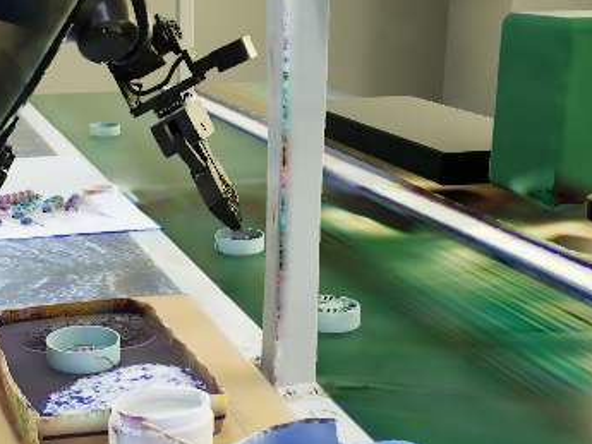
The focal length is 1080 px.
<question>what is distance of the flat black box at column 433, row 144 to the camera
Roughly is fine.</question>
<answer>6 ft</answer>
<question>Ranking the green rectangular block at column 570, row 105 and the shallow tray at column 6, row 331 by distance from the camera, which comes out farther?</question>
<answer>The green rectangular block</answer>
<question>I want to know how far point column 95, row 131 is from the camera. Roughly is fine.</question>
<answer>7 ft</answer>
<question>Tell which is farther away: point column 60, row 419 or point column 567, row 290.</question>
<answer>Point column 567, row 290</answer>
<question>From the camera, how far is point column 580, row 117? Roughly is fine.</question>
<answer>5 ft</answer>
